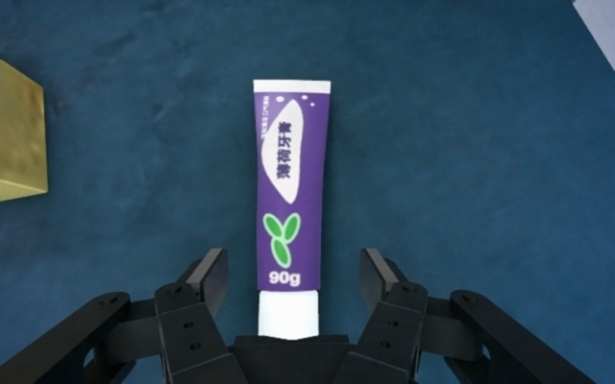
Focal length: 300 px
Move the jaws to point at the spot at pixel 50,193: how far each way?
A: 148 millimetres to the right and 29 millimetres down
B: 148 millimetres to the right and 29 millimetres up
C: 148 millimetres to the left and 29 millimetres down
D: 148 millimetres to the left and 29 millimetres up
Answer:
D
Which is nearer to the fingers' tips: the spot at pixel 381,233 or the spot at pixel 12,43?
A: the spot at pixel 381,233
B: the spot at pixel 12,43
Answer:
A
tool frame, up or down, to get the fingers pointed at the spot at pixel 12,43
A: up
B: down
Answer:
A
